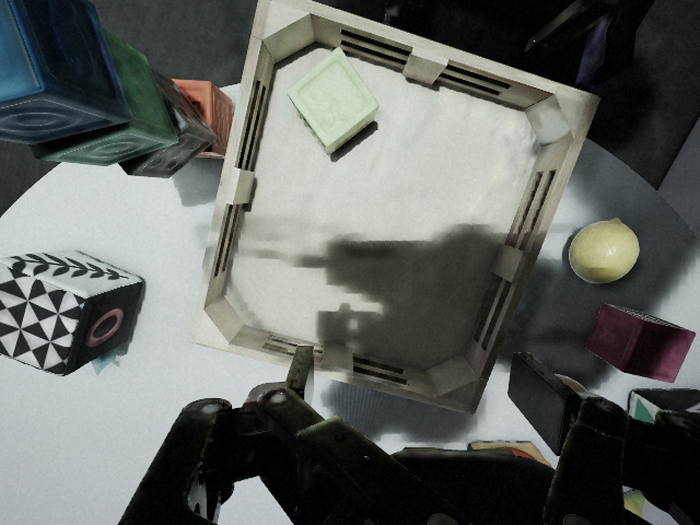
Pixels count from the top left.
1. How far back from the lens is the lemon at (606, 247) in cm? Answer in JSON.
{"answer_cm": 30.2}
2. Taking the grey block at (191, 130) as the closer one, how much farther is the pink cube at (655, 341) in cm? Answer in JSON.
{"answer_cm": 8.5}
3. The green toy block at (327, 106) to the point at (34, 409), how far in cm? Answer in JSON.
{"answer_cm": 44.5}
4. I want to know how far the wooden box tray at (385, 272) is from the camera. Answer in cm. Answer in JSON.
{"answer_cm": 34.9}
